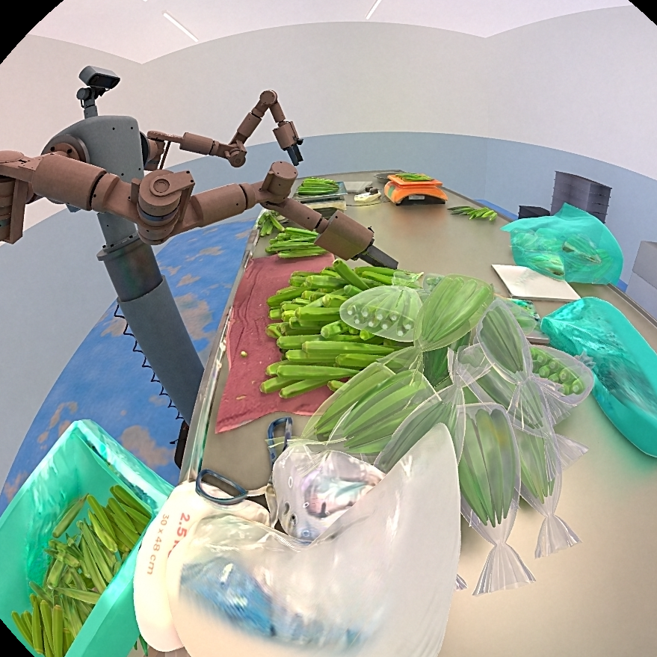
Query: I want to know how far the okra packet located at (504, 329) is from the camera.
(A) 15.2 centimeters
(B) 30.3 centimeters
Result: B
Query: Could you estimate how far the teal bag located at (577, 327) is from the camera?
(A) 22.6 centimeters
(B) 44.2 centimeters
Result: B
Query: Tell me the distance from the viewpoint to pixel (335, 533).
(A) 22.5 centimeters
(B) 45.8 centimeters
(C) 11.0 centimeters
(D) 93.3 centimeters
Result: A
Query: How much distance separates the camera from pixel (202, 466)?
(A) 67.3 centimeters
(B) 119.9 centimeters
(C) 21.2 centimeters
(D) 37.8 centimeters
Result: D
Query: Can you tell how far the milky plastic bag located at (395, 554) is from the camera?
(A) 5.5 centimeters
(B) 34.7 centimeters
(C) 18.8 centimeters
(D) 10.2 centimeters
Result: C
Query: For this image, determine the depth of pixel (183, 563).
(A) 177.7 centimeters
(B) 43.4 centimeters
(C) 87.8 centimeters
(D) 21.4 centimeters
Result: D
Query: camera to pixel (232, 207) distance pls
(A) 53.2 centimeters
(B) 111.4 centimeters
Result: A
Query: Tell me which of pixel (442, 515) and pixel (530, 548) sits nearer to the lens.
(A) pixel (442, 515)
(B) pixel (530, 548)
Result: A
